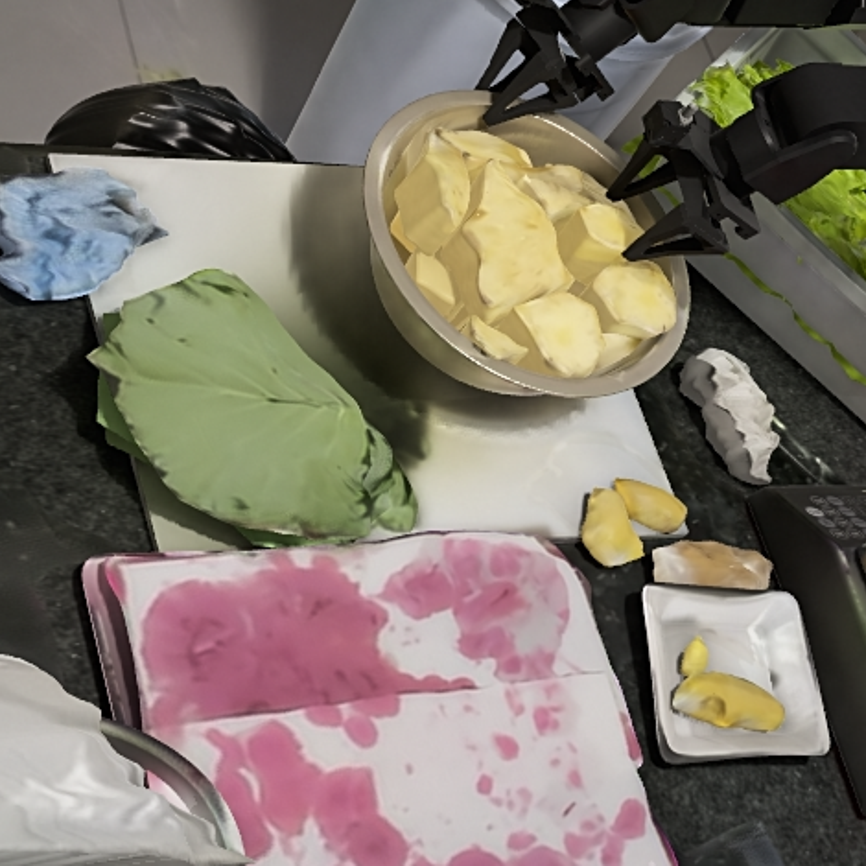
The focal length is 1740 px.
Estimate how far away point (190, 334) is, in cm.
135.7
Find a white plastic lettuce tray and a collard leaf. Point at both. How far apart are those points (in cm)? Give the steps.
White plastic lettuce tray: at (830, 279), depth ~ 152.8 cm
Collard leaf: at (225, 347), depth ~ 136.3 cm
Gap across the image ~ 53.6 cm
Depth gap = 152.8 - 136.3 = 16.5 cm
Distance = sqrt(gap across the image**2 + depth gap**2) = sqrt(53.6**2 + 16.5**2) = 56.1 cm
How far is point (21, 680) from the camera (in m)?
1.055
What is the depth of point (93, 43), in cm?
287.6
